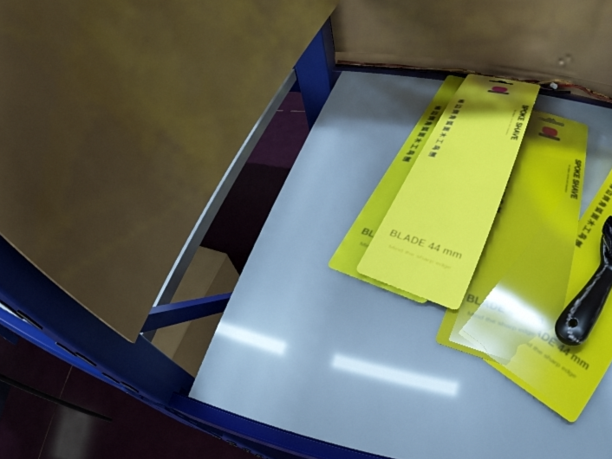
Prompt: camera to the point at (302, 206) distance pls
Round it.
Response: 37 cm

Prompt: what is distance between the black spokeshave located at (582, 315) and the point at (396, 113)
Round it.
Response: 27 cm

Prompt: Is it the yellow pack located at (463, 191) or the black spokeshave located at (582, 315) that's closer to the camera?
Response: the black spokeshave

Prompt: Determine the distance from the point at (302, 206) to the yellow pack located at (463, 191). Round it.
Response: 13 cm

